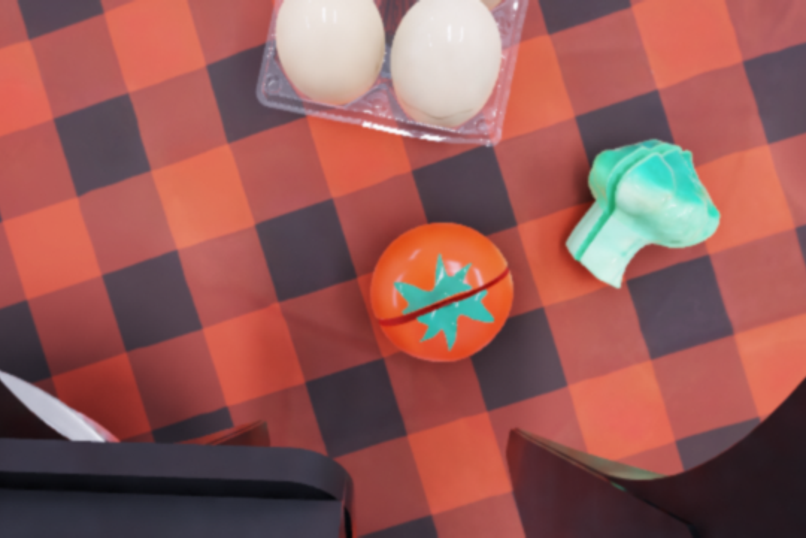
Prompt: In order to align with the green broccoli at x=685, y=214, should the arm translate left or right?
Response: right

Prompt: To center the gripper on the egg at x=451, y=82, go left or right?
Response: right

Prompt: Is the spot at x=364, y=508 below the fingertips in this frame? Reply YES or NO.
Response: YES

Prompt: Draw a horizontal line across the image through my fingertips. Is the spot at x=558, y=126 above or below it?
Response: above

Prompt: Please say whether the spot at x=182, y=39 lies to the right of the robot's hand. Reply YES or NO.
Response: NO

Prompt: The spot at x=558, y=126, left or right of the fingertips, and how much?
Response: 7.8 centimeters right

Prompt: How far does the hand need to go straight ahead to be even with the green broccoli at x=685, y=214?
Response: about 6.9 centimeters

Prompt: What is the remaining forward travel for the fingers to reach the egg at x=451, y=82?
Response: about 8.9 centimeters

